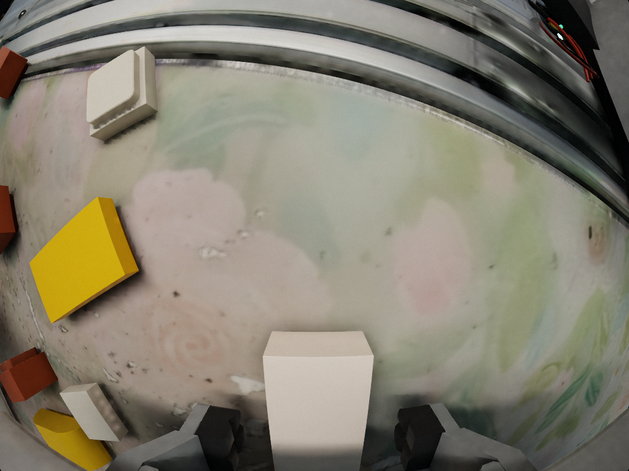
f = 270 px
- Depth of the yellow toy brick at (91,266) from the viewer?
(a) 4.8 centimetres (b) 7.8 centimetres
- b
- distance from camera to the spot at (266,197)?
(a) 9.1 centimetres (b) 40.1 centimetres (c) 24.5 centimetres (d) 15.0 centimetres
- a
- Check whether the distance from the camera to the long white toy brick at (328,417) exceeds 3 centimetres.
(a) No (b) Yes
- b
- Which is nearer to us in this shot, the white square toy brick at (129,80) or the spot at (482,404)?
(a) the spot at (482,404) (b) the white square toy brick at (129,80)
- b
